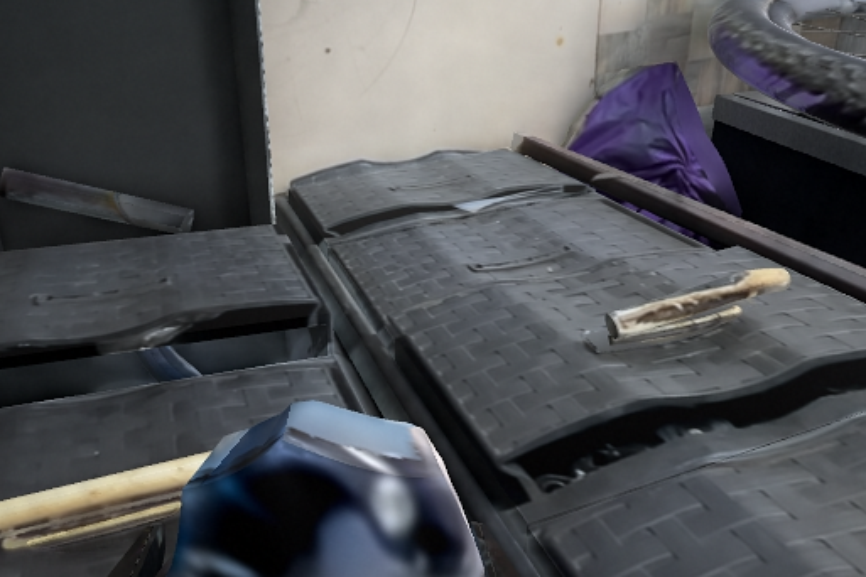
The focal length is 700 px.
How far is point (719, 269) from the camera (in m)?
0.508
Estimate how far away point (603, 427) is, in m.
0.373
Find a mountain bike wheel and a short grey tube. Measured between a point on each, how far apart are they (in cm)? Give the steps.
Mountain bike wheel: at (762, 17), depth ≈ 67.2 cm
Short grey tube: at (105, 208), depth ≈ 72.7 cm
Offset in the image plane ≈ 67.5 cm
Depth offset = 72.7 - 67.2 = 5.5 cm
Distance = √(offset in the image plane² + depth offset²) = √(67.5² + 5.5²) = 67.7 cm
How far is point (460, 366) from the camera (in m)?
0.441
